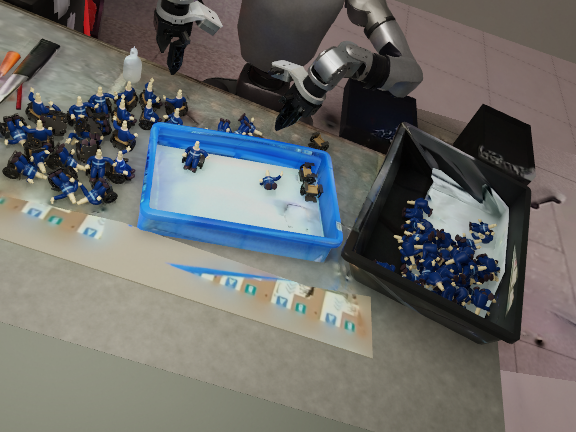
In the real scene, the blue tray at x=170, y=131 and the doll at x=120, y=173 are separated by 13.8cm, point to point.
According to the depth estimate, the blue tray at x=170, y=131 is 102.1cm from the camera.
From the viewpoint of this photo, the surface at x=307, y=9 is 106.9cm away.
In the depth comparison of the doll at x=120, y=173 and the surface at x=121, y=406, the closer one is the surface at x=121, y=406.
